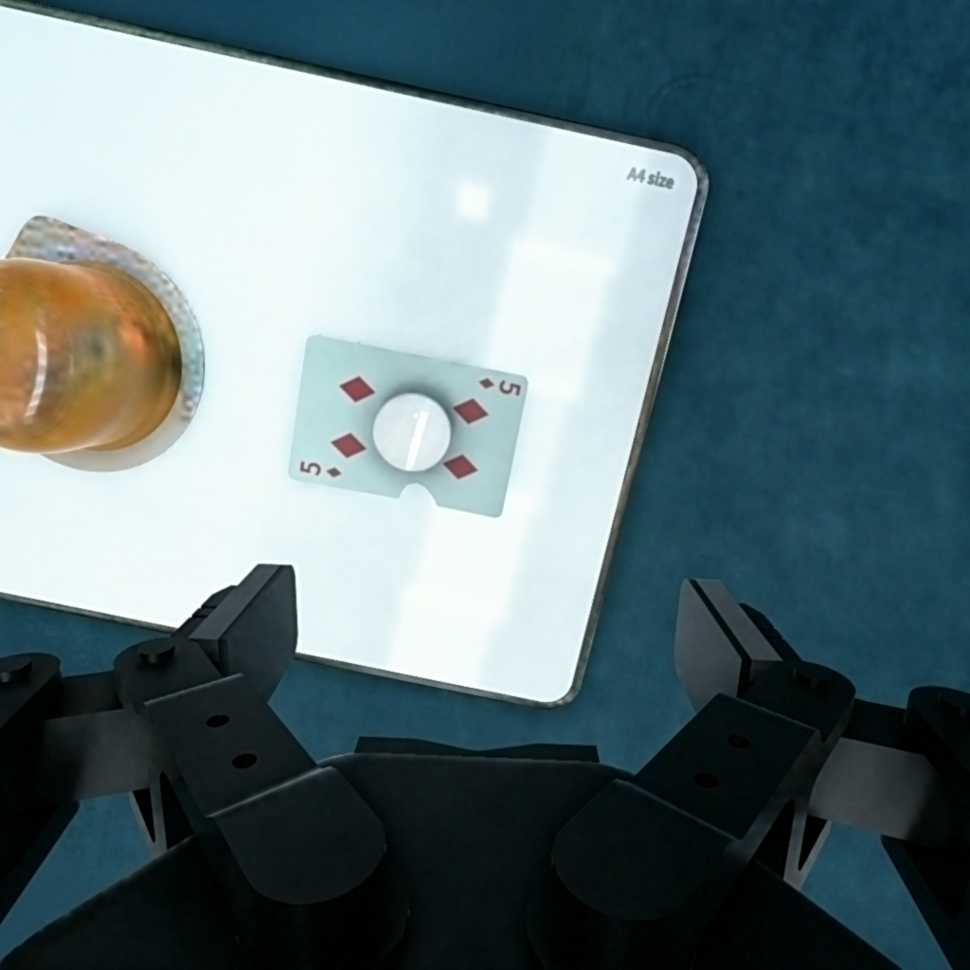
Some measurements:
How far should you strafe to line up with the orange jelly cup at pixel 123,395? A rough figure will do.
left: 5 inches
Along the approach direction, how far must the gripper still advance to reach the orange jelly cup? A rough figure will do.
~3 inches
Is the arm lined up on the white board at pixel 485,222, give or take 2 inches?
no
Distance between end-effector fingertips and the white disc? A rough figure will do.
~4 inches
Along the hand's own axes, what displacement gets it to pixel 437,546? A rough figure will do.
left: 1 inch, down: 1 inch, forward: 4 inches
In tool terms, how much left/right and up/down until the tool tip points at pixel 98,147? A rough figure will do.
left: 6 inches, up: 5 inches
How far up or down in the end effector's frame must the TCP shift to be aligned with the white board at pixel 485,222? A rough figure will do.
up: 4 inches
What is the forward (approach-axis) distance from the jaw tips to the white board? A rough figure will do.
~5 inches
